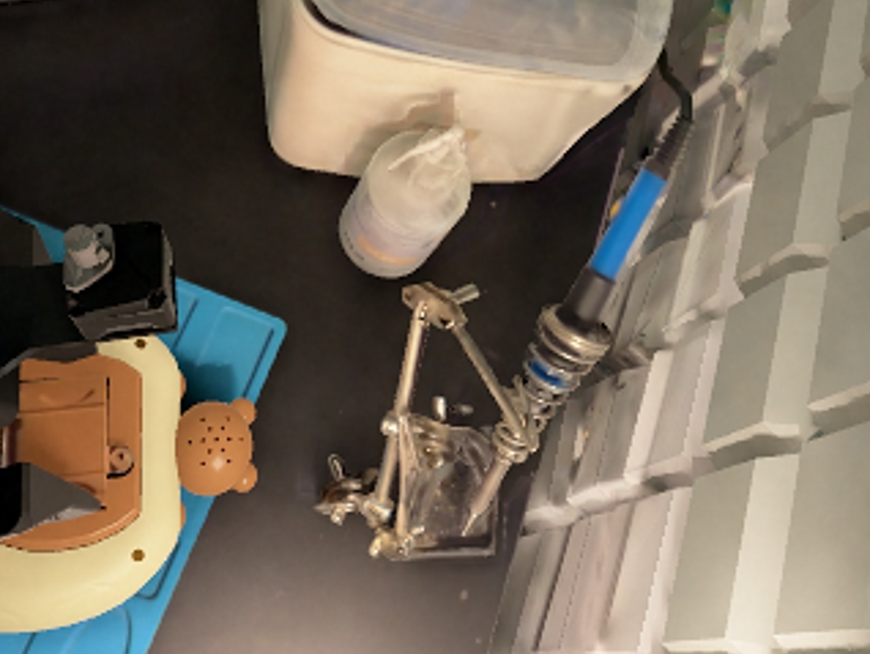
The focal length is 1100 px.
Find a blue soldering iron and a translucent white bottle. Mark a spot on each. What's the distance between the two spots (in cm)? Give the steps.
Blue soldering iron: pixel (660, 179), depth ≈ 45.3 cm
Translucent white bottle: pixel (387, 201), depth ≈ 47.7 cm
Difference across the image ≈ 11.7 cm
Depth difference = 47.7 - 45.3 = 2.4 cm
Straight-line distance = √(difference across the image² + depth difference²) = √(11.7² + 2.4²) = 11.9 cm
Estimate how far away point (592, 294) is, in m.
0.465
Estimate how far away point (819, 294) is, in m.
0.454
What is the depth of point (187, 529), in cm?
46.2
